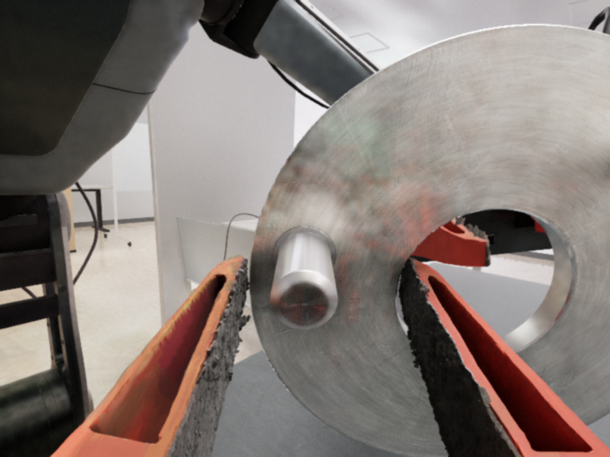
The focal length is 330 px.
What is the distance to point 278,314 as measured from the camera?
70 millimetres

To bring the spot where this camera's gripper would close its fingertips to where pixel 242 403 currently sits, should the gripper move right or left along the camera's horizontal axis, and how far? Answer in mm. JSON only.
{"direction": "left", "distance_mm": 64}

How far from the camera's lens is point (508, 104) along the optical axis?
0.079 m

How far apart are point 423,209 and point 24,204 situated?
0.535m

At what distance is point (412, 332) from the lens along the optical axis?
84 millimetres

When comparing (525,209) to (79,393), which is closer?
(525,209)

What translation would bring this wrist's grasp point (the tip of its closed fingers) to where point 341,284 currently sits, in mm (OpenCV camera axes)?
(5, -1, -5)

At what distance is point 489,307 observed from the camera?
22.26 inches

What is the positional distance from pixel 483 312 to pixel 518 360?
553 millimetres

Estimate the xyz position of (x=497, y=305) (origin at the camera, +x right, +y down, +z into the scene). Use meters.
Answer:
(0.337, 0.135, 0.574)

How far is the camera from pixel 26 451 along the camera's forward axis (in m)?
0.443

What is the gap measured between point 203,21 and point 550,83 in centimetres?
44.6

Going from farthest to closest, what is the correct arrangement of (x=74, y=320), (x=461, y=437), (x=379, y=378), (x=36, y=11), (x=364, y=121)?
1. (x=74, y=320)
2. (x=36, y=11)
3. (x=379, y=378)
4. (x=364, y=121)
5. (x=461, y=437)

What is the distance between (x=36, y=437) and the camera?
451 millimetres

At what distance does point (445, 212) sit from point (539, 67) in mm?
39

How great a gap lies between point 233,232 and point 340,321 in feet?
5.469

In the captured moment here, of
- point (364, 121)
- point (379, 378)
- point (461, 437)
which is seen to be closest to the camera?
point (461, 437)

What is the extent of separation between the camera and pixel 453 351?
64 mm

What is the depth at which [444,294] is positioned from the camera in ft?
0.277

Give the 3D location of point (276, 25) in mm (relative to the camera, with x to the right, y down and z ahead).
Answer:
(-36, -260, 421)

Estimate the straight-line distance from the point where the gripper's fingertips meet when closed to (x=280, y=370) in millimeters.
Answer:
32

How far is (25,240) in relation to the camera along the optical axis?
0.449m

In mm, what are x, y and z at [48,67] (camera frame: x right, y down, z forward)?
(-238, -150, 305)

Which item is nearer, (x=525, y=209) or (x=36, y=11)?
(x=525, y=209)

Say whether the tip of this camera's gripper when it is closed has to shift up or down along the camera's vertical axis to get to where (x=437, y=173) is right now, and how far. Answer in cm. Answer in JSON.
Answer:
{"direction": "up", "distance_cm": 3.1}

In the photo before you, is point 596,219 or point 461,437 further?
point 596,219

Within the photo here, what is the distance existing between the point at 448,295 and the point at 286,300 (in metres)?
0.043
